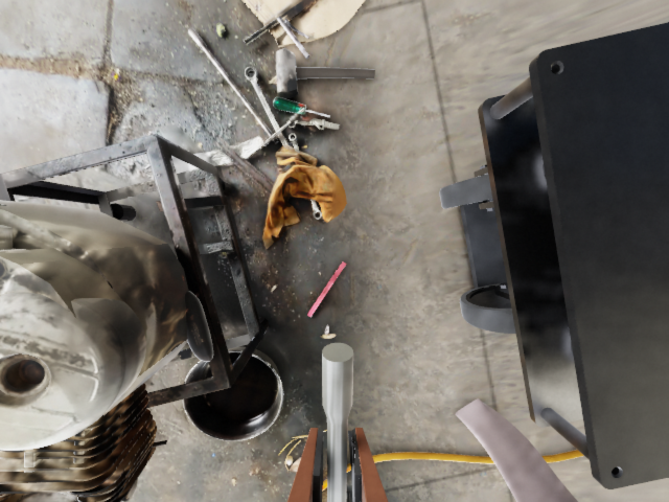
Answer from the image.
> Depth to the black metal engine stand near 178,220, please. (Unit: millimeters)
390
> i need the depth for the beige sheet near 338,15
(Unit: millimeters)
600
> If I'm looking through this camera, how far away is pixel 81,386? (Unit: millimeters)
209
> how far is the black metal engine stand near 178,220 from the orange rag near 326,191 in real life
(Unit: millimeters)
331
> In this picture, how far from the camera is pixel 579,81? (Unit: millimeters)
249
> Checking: how far is the orange rag near 326,191 from my camera right now? (Unit: millimeters)
618
> camera distance: pixel 549,417 less than pixel 665,358? Reply YES or NO.
NO
